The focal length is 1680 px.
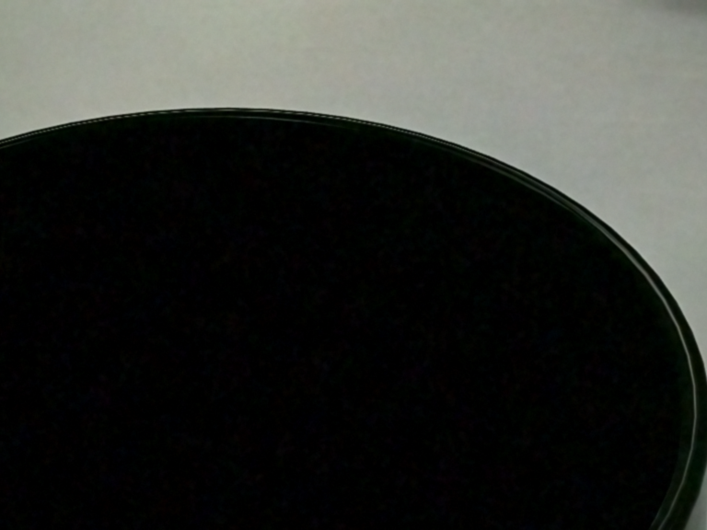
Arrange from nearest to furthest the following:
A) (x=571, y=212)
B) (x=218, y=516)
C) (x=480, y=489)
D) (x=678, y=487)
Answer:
(x=678, y=487)
(x=571, y=212)
(x=480, y=489)
(x=218, y=516)

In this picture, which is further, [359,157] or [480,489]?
[480,489]

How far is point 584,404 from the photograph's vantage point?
223mm

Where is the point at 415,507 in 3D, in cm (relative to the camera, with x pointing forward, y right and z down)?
(26.6, 1.0, 3.9)

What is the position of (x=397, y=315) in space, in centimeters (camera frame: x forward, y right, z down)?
(24.3, 0.6, 0.7)

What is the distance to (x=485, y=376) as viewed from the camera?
0.240m

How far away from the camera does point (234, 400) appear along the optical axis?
0.260m

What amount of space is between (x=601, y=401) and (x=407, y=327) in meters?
0.036

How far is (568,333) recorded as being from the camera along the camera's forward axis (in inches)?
8.65

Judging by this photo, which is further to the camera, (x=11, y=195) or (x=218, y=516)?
(x=218, y=516)

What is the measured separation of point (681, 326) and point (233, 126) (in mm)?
71

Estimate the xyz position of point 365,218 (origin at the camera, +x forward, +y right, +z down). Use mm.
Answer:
(234, 2, -6)

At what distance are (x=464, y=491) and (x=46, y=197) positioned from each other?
3.12 inches

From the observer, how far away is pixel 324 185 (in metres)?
0.232

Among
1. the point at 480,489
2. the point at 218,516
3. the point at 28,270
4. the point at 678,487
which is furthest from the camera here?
the point at 218,516

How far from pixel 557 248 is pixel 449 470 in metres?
0.056

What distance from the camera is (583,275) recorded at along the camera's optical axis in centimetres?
21.1

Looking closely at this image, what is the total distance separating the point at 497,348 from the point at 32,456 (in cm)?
7.4

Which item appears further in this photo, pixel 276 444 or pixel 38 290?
pixel 276 444

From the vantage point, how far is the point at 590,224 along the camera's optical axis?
0.206 m

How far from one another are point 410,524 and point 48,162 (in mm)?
87

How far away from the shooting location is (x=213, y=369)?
256mm

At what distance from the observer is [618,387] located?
0.212 metres
